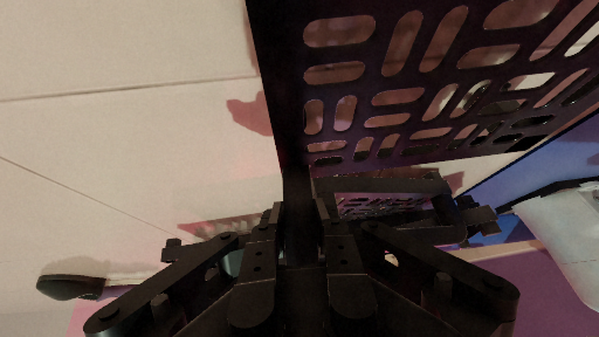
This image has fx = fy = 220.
Determine whether the dark shoe at pixel (55, 282) is positioned at a distance of less than 110 centimetres from the camera.
Yes.
Which has the larger depth value, pixel (137, 201) or pixel (408, 100)?
Pixel (137, 201).
Say which is more distant from the camera: pixel (179, 137) or pixel (156, 311).
Pixel (179, 137).
Tell me whether pixel (419, 276) is closer to the camera than pixel (8, 281).
Yes.
Estimate the distance that separates pixel (488, 229) and the dark shoe at pixel (55, 282). Round it. Say it as you would aloud.
One hundred five centimetres.
What's the length of the vector from pixel (419, 276) to pixel (156, 311)? Round it. Say it as you would aloud.
Nine centimetres.
